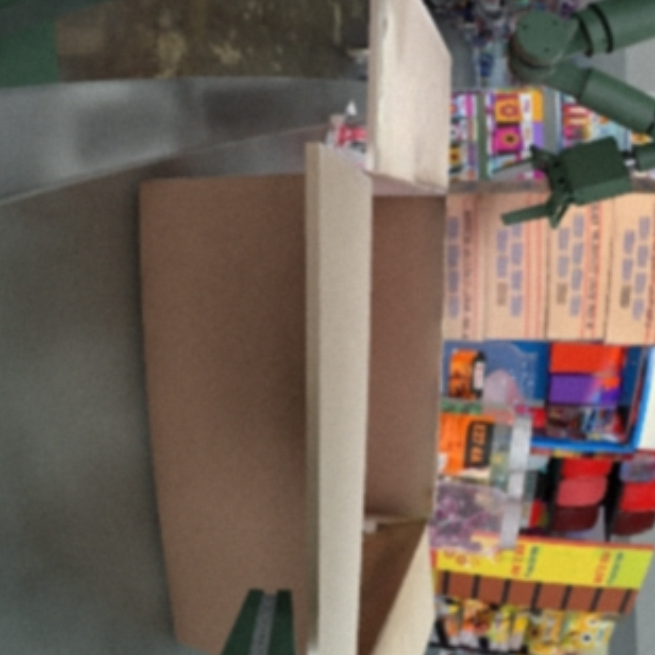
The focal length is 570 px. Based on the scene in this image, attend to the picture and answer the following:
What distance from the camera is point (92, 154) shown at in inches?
8.74

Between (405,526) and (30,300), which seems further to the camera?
(405,526)

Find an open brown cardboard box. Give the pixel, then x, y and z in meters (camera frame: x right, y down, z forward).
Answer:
(288, 364), at (-0.019, 0.018, 0.267)

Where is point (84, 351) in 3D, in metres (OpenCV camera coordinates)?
(-0.117, 0.013, 0.256)

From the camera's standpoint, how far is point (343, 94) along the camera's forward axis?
50.9 cm

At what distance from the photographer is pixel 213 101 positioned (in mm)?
306

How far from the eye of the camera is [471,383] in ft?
3.701

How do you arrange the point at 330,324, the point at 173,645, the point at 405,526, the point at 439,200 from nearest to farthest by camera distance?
the point at 330,324
the point at 173,645
the point at 439,200
the point at 405,526

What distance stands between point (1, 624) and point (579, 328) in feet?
3.226

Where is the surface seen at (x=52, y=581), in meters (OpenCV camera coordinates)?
(-0.134, 0.127, 0.236)

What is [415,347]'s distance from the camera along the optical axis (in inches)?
19.23

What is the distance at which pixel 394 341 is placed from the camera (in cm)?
49.4

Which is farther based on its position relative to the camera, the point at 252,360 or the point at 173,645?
the point at 173,645

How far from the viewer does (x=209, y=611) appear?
1.049ft

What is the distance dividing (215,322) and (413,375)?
0.257 m

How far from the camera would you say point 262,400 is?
276mm

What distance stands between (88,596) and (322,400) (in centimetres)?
21.5

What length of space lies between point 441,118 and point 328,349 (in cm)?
30.8
